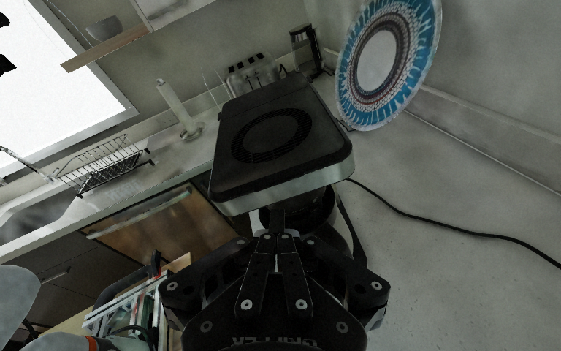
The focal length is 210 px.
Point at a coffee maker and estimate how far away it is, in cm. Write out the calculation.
Location: (299, 159)
Endpoints: (208, 186), (354, 168)
Size in pixels = √((354 - 208)² + (186 - 168)²) = 147 px
Real size ≈ 16.3 cm
Distance = focal length · real size / size in pixels = 210 · 16.3 / 147 = 23.3 cm
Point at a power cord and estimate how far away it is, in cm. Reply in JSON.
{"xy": [367, 189], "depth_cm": 53.0}
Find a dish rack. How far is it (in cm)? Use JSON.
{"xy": [107, 174], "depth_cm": 117.4}
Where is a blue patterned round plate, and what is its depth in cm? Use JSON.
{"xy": [406, 47], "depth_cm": 57.1}
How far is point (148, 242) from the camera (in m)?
1.199
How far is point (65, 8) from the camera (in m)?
1.028
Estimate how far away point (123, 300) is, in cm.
68.8
